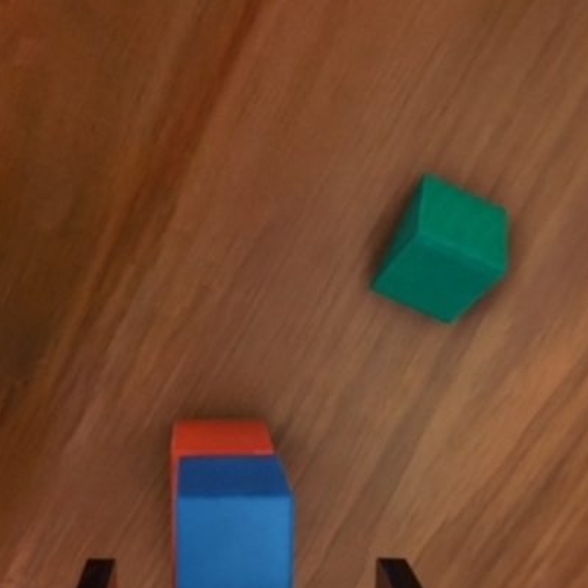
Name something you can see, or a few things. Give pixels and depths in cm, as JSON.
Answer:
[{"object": "green block", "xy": [435, 233], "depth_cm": 19.2}]

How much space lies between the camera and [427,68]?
207 mm

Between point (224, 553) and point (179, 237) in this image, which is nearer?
point (224, 553)

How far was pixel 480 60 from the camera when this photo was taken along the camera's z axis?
209 mm

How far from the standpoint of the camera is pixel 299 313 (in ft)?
0.684

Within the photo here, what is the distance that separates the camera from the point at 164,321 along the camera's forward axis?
20.2 centimetres

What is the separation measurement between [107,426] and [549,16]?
185 mm

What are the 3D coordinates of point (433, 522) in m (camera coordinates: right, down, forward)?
(0.047, 0.079, 0.223)

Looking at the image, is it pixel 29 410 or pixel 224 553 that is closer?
pixel 224 553

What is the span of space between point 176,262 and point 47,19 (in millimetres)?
80

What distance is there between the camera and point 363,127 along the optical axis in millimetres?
205

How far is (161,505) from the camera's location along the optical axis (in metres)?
0.208

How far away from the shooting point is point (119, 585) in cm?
20.9

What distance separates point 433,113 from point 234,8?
6.8 centimetres

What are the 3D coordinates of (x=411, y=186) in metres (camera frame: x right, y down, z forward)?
(0.035, -0.033, 0.210)

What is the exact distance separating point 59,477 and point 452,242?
0.143 metres

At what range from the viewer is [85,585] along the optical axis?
14.3 centimetres

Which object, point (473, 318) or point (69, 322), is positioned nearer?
point (69, 322)
